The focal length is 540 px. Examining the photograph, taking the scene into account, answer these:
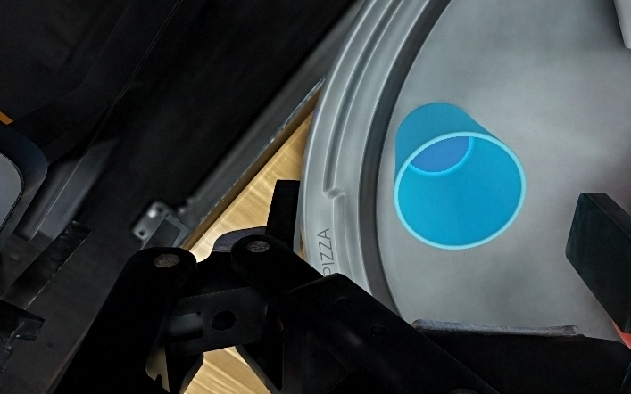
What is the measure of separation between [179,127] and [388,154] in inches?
33.13

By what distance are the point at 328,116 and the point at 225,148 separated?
834 mm

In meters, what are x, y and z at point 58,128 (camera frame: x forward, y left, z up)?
(0.747, 0.360, 0.096)

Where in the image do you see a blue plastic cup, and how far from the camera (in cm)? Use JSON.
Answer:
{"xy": [482, 184], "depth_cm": 20.1}

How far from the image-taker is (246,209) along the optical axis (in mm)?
243

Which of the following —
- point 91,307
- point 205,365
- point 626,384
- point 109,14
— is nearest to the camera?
point 626,384

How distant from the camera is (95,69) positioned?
88.6 centimetres

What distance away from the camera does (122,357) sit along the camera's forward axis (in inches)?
3.32

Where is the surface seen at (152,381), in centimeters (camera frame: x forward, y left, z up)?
(8.0, 2.4, -2.7)

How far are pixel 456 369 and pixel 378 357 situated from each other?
0.036 ft

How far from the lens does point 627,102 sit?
0.211 m

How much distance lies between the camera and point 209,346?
11.5cm

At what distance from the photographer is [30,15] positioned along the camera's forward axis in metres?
0.935

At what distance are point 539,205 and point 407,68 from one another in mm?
84

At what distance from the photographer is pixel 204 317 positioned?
4.41 inches

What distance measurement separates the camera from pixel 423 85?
0.213 meters

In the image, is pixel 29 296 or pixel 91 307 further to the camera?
pixel 91 307

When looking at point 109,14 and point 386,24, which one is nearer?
point 386,24
